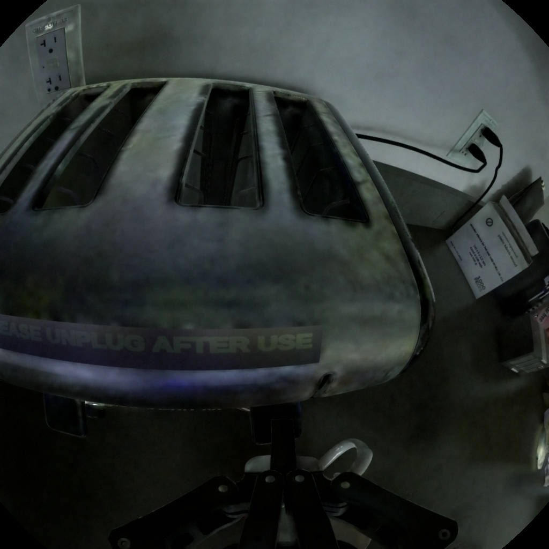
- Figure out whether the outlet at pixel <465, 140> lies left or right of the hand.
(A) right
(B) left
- A
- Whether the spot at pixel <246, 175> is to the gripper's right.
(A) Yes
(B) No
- B
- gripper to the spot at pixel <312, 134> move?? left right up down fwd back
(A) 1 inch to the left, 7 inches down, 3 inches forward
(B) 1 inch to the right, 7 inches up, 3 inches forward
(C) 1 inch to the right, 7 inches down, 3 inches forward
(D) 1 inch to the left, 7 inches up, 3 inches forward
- B
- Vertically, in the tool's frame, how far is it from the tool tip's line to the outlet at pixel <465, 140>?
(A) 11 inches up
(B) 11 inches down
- A
